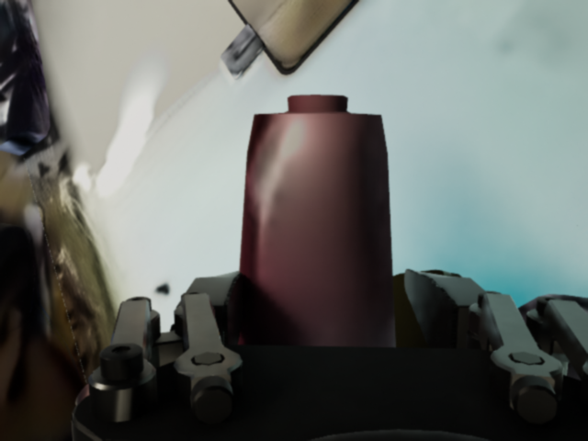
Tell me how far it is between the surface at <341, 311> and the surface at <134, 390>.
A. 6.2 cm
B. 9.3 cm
B
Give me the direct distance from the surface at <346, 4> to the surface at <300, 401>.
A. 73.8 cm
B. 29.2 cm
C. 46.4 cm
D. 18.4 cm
B
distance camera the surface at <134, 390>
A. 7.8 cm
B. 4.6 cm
A
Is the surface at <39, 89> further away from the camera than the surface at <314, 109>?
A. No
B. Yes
B
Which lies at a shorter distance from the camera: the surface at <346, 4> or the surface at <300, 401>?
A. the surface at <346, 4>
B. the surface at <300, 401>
B
